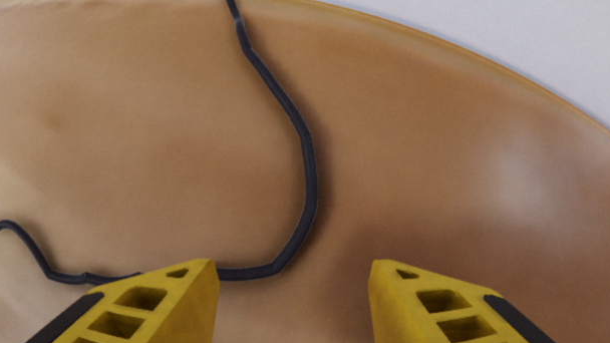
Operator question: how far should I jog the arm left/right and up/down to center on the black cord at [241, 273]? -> 25 mm to the left and 33 mm down
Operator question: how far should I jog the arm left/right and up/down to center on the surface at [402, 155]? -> 58 mm to the right and 0 mm up
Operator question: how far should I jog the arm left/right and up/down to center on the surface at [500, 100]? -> 141 mm to the right and 28 mm up
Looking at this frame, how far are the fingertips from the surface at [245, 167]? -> 79 mm
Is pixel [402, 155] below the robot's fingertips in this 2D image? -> no
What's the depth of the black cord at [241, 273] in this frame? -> 130 mm
